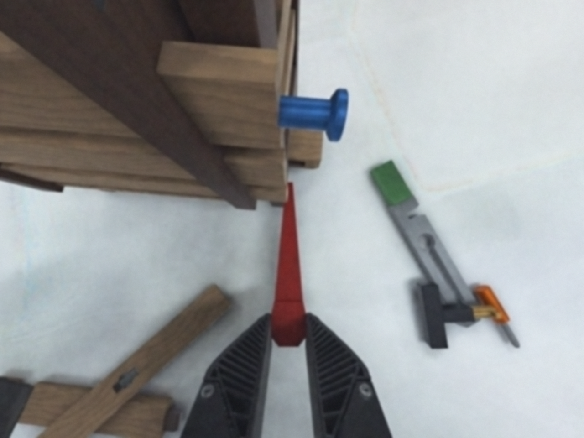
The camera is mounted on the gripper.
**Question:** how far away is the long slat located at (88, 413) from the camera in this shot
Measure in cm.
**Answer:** 13.7 cm.

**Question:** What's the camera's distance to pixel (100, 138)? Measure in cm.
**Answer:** 6.5 cm.

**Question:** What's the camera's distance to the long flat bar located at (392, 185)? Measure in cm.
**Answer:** 16.7 cm.

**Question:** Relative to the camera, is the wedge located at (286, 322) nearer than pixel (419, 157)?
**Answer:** Yes.

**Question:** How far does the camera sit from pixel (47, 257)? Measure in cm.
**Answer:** 16.9 cm.

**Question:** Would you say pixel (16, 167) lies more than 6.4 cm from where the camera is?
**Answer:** Yes.

